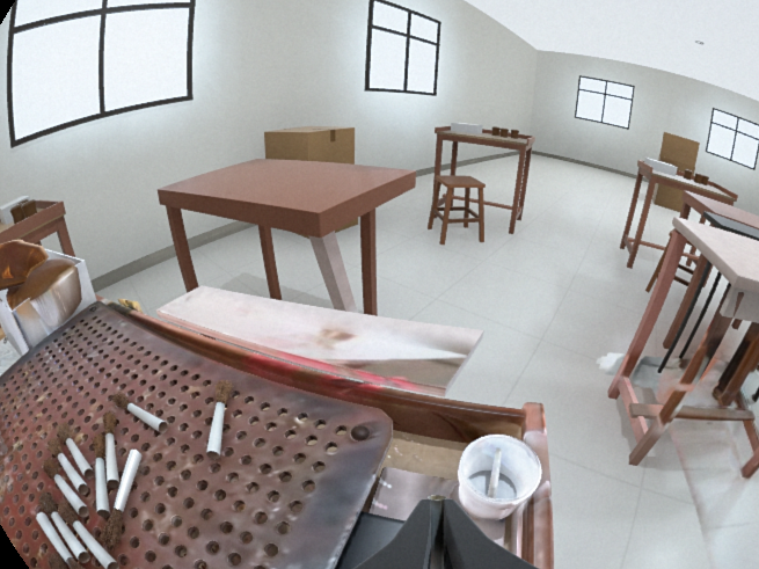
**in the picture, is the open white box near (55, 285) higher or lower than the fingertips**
Higher

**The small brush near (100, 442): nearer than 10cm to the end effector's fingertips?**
No

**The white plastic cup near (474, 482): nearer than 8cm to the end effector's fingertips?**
No

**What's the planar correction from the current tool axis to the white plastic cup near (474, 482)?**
2.7cm right and 6.2cm down

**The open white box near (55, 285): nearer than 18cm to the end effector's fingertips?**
No

